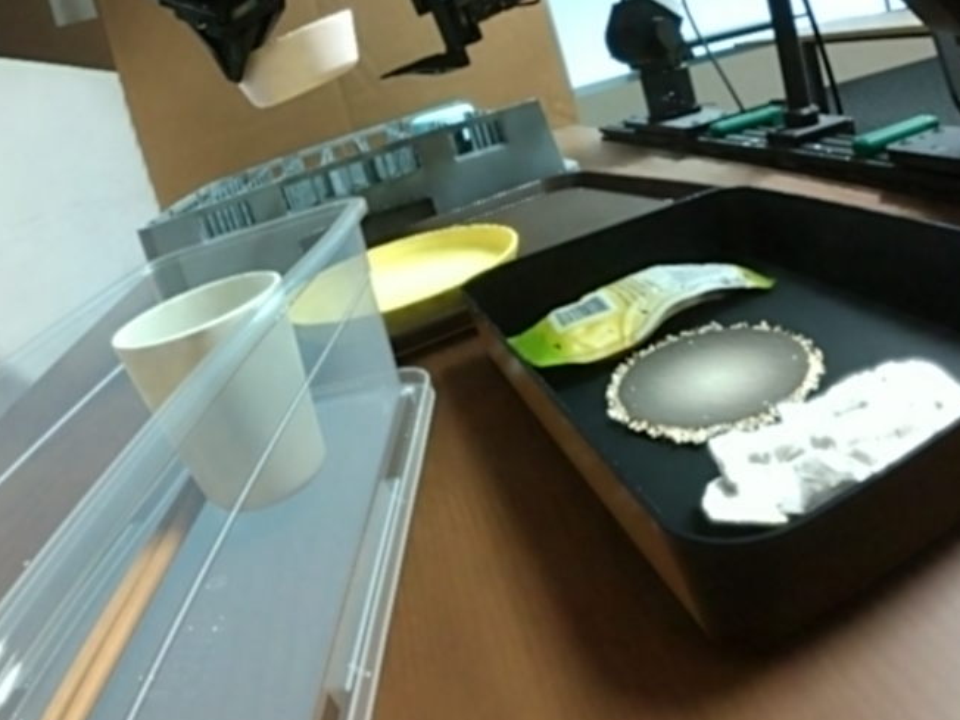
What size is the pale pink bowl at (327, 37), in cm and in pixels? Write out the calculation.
Real size ≈ 10.4 cm
Edges: (241, 87), (354, 37)
Size in pixels = sqrt((354 - 241)^2 + (87 - 37)^2) = 124 px
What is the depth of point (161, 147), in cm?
121.0
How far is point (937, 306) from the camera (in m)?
0.262
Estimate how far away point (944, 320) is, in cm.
25.9
